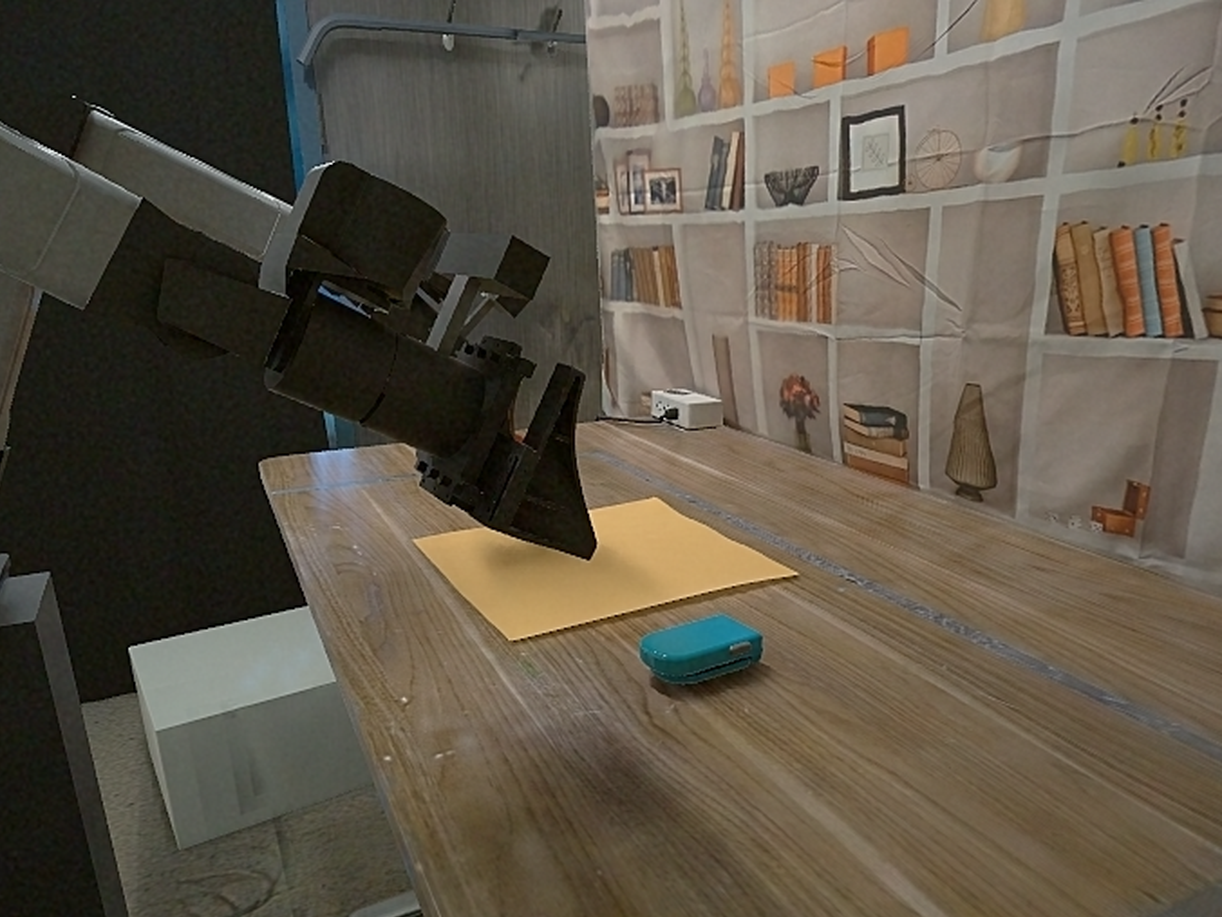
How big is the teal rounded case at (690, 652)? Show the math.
Actual size ≈ 9.3 cm
Edges: (645, 665), (761, 634)
Size in the image = √((761 − 645)² + (665 − 634)²) = 120 px
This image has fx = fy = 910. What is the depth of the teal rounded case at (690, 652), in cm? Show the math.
Distance = focal length × actual size / size in the image = 910 × 9.3 / 120 = 70.5 cm
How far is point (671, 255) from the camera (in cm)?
157.1
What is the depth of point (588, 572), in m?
0.897
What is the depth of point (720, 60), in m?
1.351
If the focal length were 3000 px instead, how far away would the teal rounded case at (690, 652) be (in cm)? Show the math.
Distance = focal length × actual size / size in the image = 3000 × 9.3 / 120 = 232.5 cm
